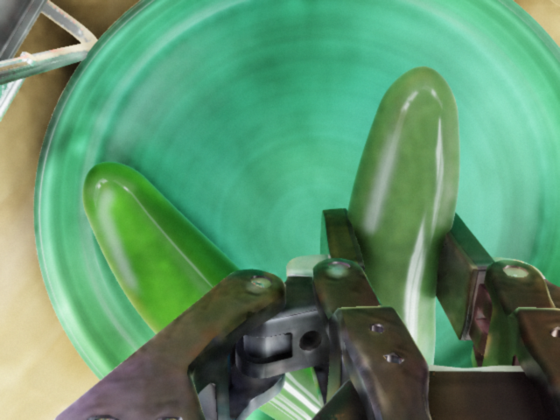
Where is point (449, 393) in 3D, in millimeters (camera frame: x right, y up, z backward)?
(28, -31, -92)

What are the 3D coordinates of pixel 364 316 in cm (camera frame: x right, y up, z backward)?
(1.5, -1.9, -10.1)

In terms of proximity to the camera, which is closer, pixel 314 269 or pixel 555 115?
pixel 314 269

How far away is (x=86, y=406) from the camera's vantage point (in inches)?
3.35

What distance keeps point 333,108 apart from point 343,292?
3.31 inches

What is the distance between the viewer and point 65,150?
0.177 m

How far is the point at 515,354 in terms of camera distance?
0.334 ft

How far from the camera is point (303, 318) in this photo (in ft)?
0.396

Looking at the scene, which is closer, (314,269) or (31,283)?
(314,269)

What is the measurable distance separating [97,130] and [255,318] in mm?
104

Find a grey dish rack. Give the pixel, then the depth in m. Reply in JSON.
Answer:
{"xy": [35, 62], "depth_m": 0.126}

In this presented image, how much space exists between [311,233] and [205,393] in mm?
100

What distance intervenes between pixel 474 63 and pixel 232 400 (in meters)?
0.128

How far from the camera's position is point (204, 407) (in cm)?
10.8

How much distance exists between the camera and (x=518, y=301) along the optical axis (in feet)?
0.374

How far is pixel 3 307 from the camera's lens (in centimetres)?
21.5

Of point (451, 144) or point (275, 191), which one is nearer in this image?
point (451, 144)

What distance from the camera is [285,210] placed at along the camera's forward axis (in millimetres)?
196
